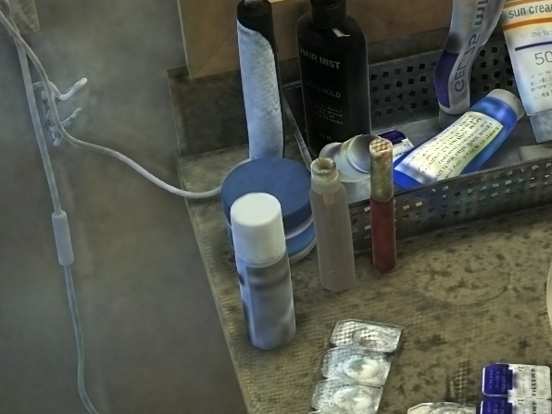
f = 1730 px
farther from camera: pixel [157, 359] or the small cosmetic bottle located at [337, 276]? pixel [157, 359]
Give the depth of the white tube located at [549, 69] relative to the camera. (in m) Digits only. 1.33
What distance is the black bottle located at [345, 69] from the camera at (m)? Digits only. 1.29
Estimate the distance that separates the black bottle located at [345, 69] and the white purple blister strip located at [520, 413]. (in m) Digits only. 0.31
